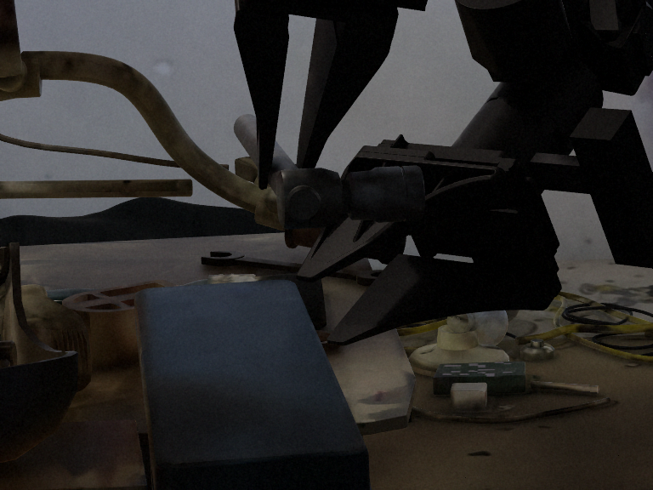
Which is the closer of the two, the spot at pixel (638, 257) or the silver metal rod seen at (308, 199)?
The silver metal rod seen at (308, 199).
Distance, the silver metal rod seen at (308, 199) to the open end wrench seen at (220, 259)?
69.6 cm.
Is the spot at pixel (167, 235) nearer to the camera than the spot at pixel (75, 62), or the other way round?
The spot at pixel (75, 62).
